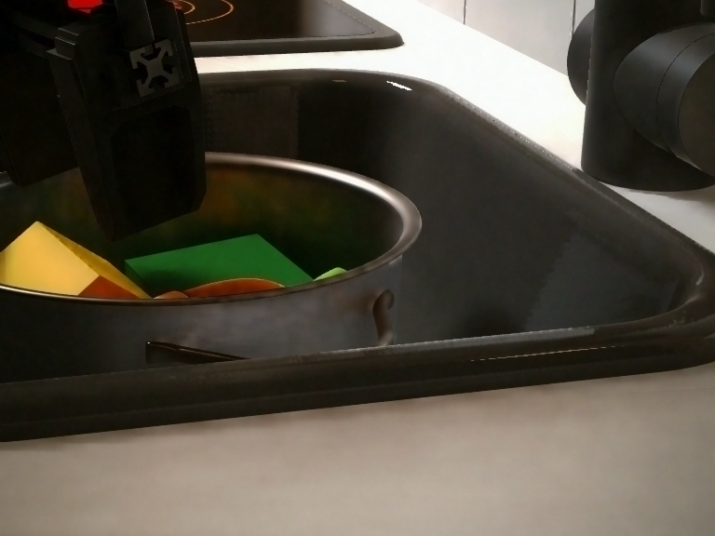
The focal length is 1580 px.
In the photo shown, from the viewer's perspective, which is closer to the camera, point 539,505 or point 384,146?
point 539,505

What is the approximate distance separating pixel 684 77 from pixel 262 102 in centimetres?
16.4

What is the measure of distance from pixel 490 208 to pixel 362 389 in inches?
6.21

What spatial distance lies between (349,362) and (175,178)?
0.363ft

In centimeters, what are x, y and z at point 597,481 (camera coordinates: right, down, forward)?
(3.6, 3.2, 23.9)

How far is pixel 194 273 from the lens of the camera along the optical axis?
40.7 centimetres

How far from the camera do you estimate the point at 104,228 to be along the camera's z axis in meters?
0.357

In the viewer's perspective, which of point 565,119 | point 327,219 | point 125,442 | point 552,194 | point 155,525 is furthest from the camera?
point 565,119

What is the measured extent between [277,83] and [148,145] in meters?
0.135

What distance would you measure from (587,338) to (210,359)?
85mm

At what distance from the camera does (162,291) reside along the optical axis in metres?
0.397

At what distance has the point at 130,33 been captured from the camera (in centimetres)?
32.7

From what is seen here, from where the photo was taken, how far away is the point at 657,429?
25.7 centimetres

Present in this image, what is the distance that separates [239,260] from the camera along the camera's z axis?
41.5cm

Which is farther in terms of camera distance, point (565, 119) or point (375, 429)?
point (565, 119)

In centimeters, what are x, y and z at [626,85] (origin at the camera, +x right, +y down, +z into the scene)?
(6.5, -4.4, 38.1)

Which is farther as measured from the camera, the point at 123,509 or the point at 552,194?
the point at 552,194

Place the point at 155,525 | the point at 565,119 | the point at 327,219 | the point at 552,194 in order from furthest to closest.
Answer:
the point at 565,119
the point at 327,219
the point at 552,194
the point at 155,525

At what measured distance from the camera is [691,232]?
359 millimetres

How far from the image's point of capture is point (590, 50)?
1.304ft

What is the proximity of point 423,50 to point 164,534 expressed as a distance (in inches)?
14.12

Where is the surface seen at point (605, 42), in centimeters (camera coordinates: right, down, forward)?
(6.1, -5.5, 38.7)

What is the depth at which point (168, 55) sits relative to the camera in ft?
1.086
